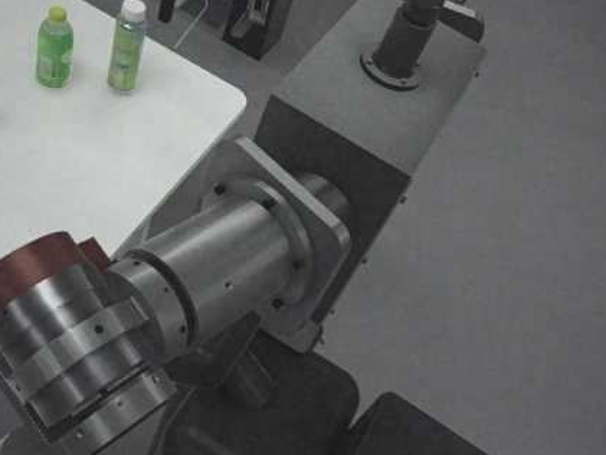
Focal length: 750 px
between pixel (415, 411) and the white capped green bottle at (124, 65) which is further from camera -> The white capped green bottle at (124, 65)
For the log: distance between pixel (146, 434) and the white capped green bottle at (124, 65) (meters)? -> 0.91 meters
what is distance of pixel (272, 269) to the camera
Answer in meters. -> 0.68 meters
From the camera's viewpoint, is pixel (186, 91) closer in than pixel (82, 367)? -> No
